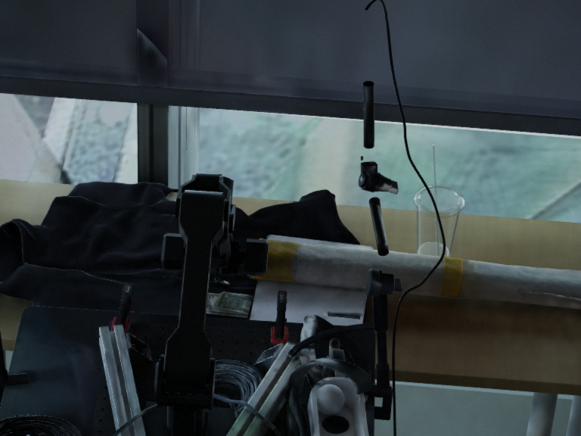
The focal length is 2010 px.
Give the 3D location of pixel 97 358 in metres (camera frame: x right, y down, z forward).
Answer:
(-0.316, 0.231, 3.305)

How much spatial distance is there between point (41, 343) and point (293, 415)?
46.1 cm

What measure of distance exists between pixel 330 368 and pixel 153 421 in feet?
0.947

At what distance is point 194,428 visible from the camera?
120.22 inches

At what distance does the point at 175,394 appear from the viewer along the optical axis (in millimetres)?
3033

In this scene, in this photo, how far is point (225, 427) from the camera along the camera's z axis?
3125 millimetres

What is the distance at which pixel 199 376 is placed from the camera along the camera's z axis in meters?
3.020

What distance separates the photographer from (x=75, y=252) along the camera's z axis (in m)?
3.674

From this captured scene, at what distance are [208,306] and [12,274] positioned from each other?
0.358 metres

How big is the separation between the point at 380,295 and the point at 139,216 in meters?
0.772

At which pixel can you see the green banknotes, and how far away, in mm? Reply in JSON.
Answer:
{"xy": [216, 304], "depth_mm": 3573}

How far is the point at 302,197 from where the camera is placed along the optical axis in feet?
12.487

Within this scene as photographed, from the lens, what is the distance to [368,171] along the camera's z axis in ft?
10.656

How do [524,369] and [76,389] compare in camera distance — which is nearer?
[76,389]

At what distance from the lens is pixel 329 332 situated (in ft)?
10.613

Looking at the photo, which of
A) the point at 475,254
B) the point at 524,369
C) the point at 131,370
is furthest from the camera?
the point at 475,254

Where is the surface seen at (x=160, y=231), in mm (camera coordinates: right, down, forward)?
(-241, 25, 3736)

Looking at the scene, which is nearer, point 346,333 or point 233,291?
point 346,333
